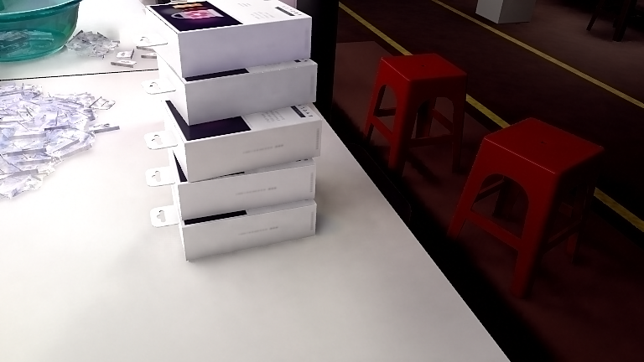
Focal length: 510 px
Relative to the camera, the box at pixel (244,144) sits at a depth of 57 cm.
Relative to the camera, the surface at (412,325) sits at a depth of 54 cm.
Relative to the camera, the stool at pixel (423,89) sits at a depth of 204 cm.
Relative to the camera, the surface at (241,175) sits at a depth of 58 cm.
